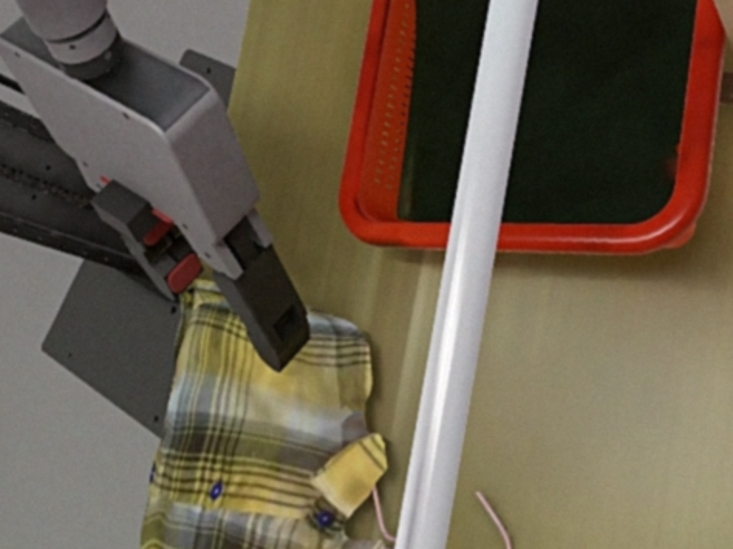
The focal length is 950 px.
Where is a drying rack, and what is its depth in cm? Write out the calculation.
Location: (432, 495)
Endpoints: (439, 289), (486, 298)
Span in the image = √((486 − 439)² + (298 − 289)²) = 48 px
True span ≈ 1.4 cm
Depth = focal length × true span / span in the image = 950 × 1.4 / 48 = 27.7 cm
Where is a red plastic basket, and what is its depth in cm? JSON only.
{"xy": [368, 221], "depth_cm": 69.8}
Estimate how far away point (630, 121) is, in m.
0.68
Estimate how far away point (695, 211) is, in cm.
56.7
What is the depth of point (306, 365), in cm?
78.5
